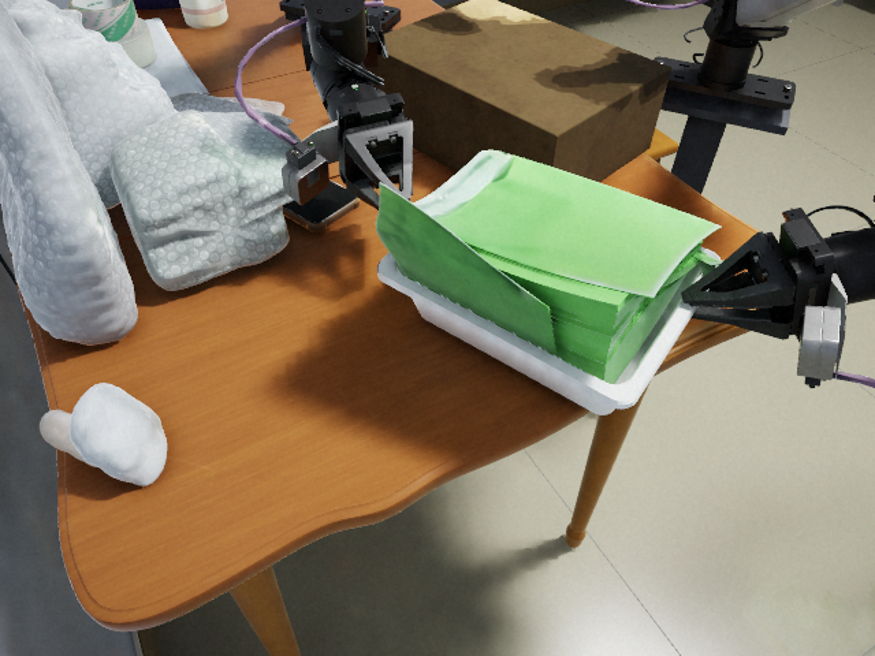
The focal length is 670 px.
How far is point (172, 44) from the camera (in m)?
1.09
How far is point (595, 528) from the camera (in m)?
1.33
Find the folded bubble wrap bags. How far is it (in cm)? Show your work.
Location: (190, 227)
Edge pixels: (184, 110), (238, 267)
Size in the image = √((238 − 184)² + (267 − 110)²) = 166 px
Actual size ≈ 17.1 cm
Distance = focal length × actual size / size in the image = 670 × 17.1 / 166 = 69.0 cm
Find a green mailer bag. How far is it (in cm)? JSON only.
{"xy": [473, 200], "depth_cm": 62.0}
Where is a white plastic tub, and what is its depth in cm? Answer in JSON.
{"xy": [630, 380], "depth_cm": 52.2}
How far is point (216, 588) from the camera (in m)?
0.50
